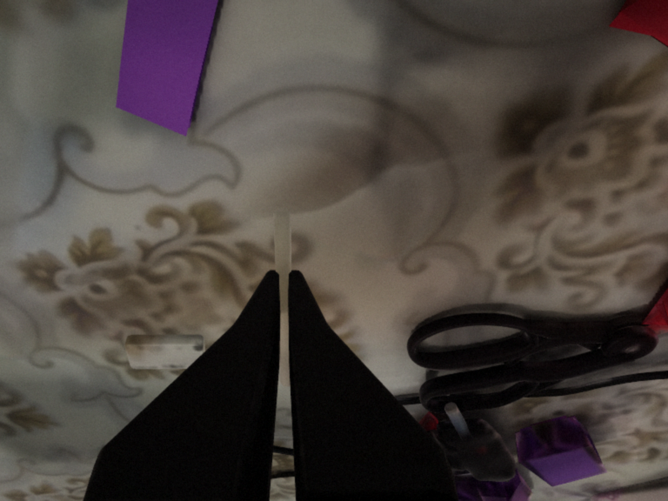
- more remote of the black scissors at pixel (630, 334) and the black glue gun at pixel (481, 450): black glue gun
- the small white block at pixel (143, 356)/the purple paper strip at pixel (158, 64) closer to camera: purple paper strip
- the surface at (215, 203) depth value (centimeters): 20.3
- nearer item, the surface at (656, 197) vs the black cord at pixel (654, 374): surface at (656, 197)
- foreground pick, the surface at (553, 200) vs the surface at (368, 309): surface at (553, 200)
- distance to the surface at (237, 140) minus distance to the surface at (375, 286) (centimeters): -6.3
